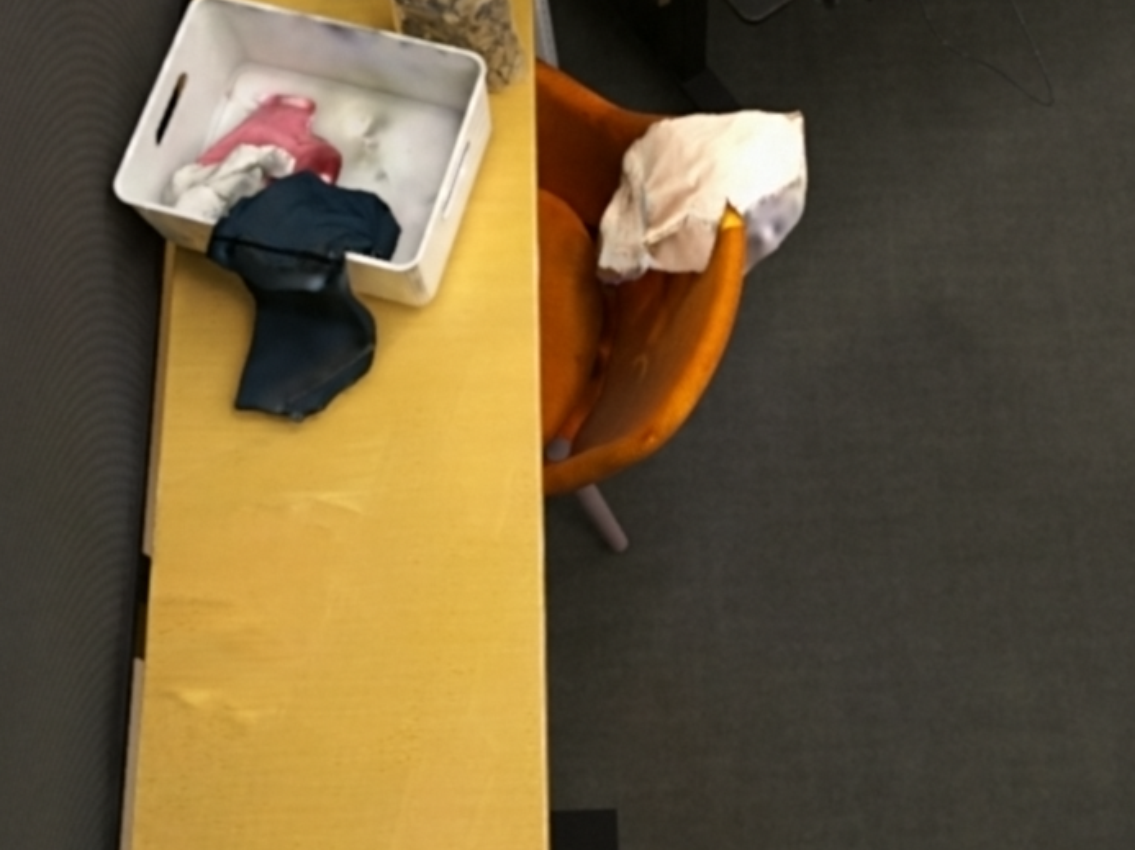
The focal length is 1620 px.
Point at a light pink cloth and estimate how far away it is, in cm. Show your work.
Position in the image: (742, 154)
Opposite edges: (612, 201), (805, 189)
Size in pixels = sqrt((805 - 612)**2 + (201 - 189)**2) = 193 px
True size ~ 25.0 cm
Depth = focal length * true size / size in pixels = 1620 * 25.0 / 193 = 209.8 cm
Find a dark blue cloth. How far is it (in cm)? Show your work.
Position in the image: (302, 307)
Opposite edges: (265, 414), (318, 175)
Size in pixels = sqrt((318 - 265)**2 + (414 - 175)**2) = 245 px
True size ~ 29.1 cm
Depth = focal length * true size / size in pixels = 1620 * 29.1 / 245 = 192.4 cm
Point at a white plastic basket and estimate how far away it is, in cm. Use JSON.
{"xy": [385, 112], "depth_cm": 209.1}
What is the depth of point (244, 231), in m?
1.851
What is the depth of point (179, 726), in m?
1.817
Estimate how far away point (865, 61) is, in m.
2.920
